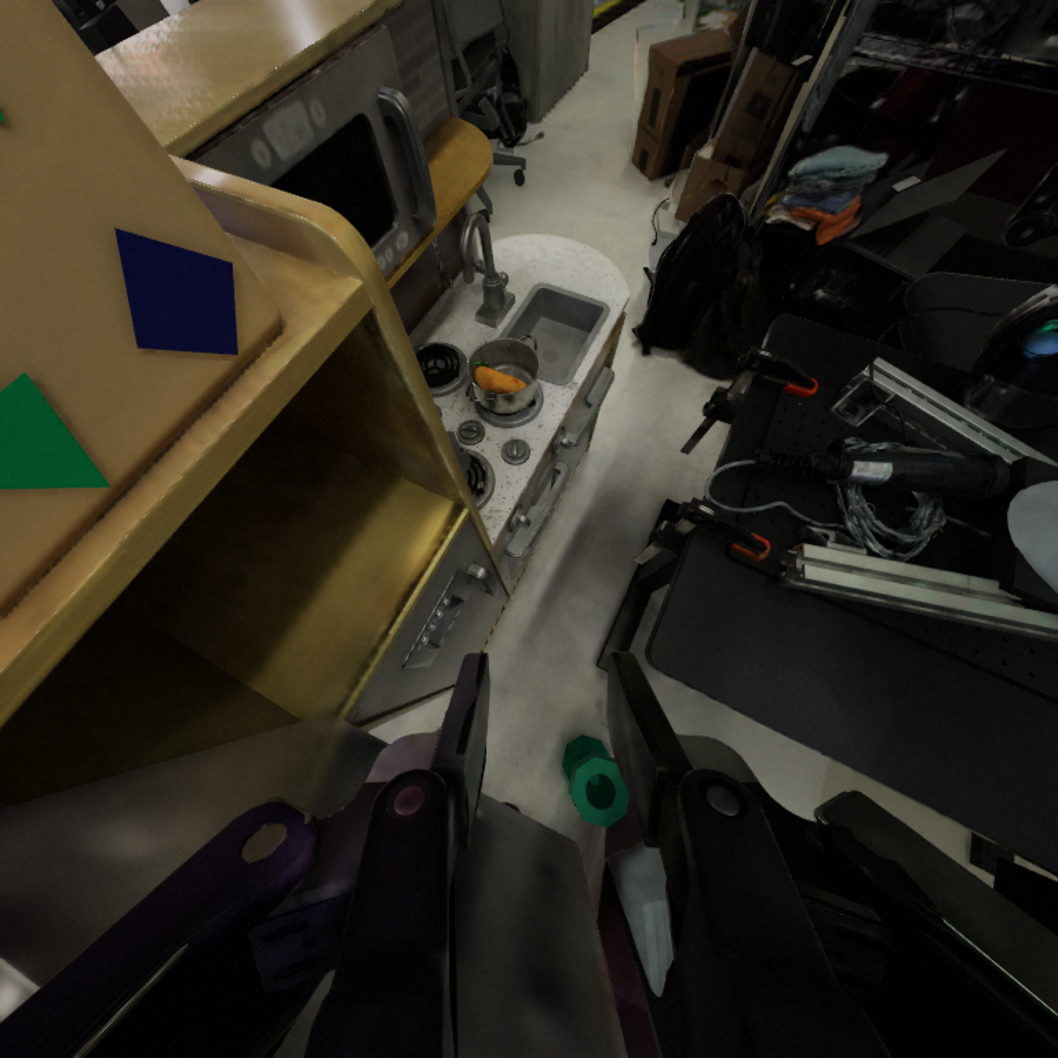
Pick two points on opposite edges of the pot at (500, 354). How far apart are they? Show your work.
Actual size ≈ 13.8 cm
Edge pixels: (502, 337), (502, 412)
Size in the image = 412 − 337 = 75 px
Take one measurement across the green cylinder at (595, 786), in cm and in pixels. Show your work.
Actual size ≈ 23.1 cm
Edge pixels: (576, 738), (611, 824)
Size in the image = √((611 − 576)² + (824 − 738)²) = 93 px
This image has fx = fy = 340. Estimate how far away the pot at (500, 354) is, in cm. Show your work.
Depth = focal length × actual size ÷ size in the image = 340 × 13.8 ÷ 75 = 62.6 cm
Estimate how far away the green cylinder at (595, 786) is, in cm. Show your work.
Depth = focal length × actual size ÷ size in the image = 340 × 23.1 ÷ 93 = 84.5 cm
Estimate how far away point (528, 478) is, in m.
0.613
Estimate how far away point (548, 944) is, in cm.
17.0
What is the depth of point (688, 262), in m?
1.234
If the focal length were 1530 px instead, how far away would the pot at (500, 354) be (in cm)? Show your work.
Depth = focal length × actual size ÷ size in the image = 1530 × 13.8 ÷ 75 = 281.5 cm
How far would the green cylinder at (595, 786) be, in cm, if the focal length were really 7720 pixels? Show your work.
Depth = focal length × actual size ÷ size in the image = 7720 × 23.1 ÷ 93 = 1917.5 cm
